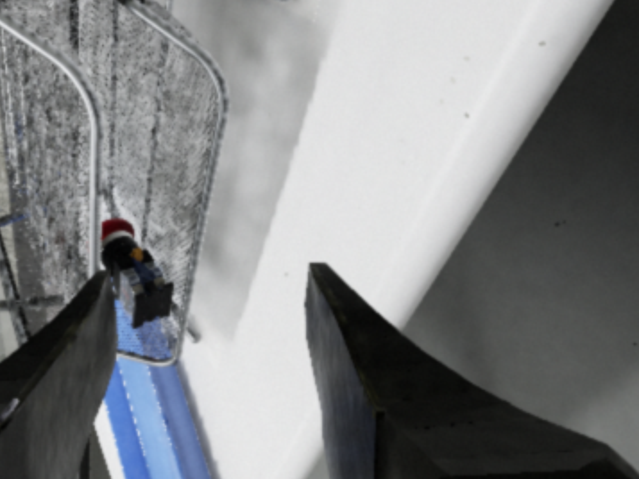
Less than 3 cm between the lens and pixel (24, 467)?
no
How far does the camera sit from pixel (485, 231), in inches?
43.7 in
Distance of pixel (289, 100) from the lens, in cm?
24.2 cm
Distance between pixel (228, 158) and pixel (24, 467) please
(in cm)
24.9 cm
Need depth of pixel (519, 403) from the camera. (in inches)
46.4 in
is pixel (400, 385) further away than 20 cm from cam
no
